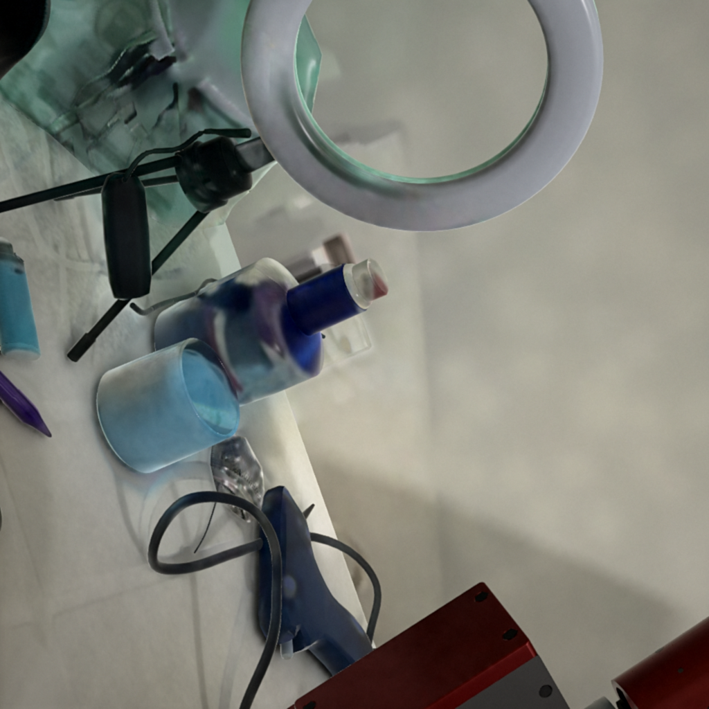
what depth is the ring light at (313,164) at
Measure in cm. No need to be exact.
roughly 55 cm
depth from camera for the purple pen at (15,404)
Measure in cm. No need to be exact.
roughly 55 cm
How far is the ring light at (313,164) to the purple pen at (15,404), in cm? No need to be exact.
roughly 18 cm
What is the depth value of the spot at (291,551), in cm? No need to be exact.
roughly 70 cm
